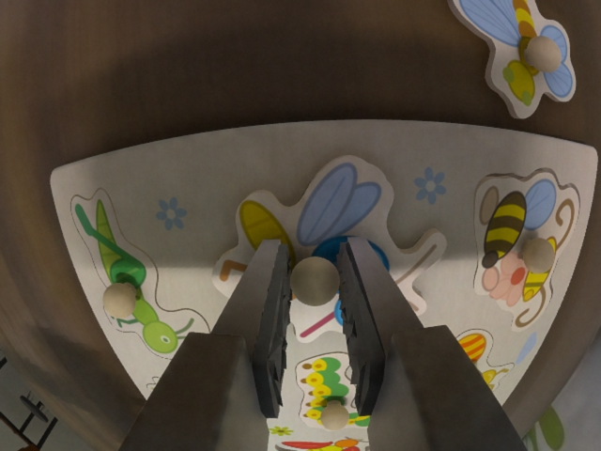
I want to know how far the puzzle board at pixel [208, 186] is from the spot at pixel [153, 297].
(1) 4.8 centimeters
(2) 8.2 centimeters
1
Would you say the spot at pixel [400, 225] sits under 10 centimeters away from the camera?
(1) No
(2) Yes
2
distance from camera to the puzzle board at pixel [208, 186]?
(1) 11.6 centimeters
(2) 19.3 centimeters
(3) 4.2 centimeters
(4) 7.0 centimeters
4
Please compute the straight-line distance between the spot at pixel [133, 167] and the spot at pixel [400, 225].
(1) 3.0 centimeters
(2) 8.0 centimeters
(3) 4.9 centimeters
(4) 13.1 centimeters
2
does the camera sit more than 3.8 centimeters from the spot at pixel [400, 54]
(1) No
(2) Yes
2
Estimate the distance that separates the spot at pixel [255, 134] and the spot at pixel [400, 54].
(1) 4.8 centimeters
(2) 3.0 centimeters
1
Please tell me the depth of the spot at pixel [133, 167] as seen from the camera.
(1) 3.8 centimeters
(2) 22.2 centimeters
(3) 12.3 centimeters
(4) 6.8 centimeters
4
